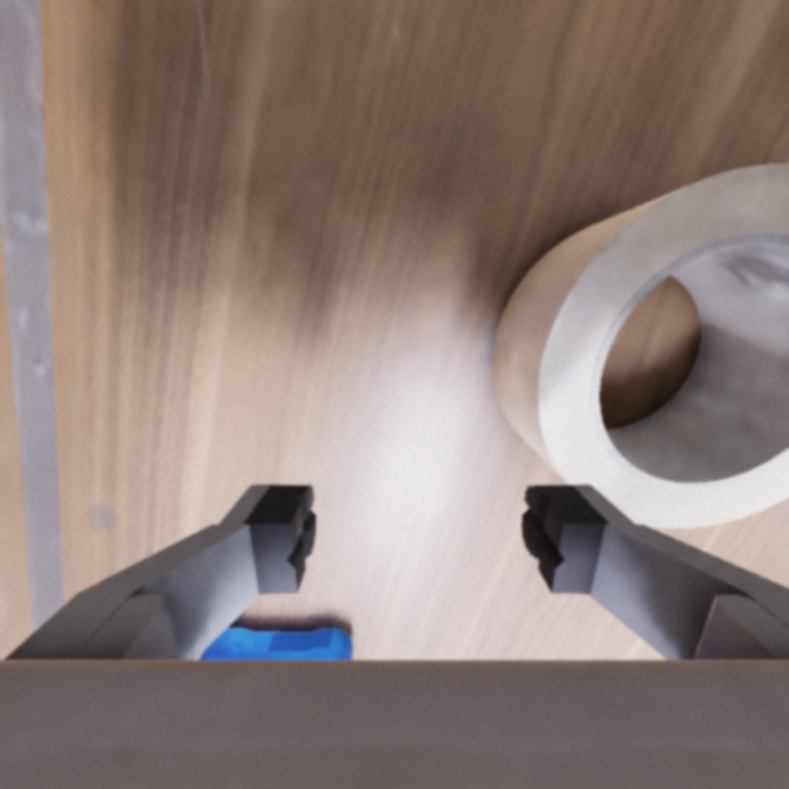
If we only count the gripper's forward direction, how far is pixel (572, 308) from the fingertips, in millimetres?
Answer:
25 millimetres
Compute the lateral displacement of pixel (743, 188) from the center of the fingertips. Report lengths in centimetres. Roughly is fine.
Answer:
right 9 centimetres
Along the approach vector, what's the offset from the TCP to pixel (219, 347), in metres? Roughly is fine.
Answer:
0.07 metres
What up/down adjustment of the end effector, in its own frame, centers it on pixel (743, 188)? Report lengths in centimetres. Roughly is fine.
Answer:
up 8 centimetres
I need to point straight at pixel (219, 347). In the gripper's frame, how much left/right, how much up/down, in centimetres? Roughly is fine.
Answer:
left 9 centimetres / up 3 centimetres
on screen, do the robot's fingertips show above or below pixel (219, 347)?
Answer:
below
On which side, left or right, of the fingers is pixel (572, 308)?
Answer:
right
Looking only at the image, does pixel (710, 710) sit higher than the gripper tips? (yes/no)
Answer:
no
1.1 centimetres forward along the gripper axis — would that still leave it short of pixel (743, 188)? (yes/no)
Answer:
yes
